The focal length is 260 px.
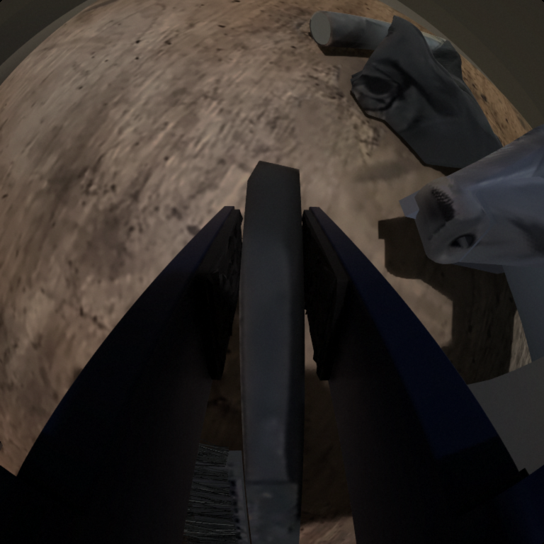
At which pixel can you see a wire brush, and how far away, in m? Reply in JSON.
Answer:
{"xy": [281, 297], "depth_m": 0.078}

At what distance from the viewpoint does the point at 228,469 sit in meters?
0.080

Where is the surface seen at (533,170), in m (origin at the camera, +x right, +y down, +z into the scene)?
(0.112, -0.044, 0.067)

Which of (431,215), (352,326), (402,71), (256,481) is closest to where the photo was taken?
(352,326)

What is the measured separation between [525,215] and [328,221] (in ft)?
0.268

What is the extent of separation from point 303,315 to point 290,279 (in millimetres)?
11

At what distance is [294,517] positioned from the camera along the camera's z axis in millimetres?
67

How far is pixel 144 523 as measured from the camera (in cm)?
1.6

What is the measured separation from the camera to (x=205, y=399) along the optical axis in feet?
0.153

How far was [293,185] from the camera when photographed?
83mm

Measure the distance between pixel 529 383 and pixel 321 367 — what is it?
8.9 cm

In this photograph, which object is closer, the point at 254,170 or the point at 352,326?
the point at 352,326

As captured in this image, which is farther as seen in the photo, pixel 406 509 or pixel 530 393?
pixel 530 393

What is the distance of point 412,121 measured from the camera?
0.128 m

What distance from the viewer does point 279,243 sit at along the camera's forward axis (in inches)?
3.15

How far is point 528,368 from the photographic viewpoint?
61 millimetres

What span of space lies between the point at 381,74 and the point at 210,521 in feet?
0.822

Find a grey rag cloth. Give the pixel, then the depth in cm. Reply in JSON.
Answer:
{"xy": [434, 81], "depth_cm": 11.3}

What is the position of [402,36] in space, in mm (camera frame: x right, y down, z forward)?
(79, -143, 100)
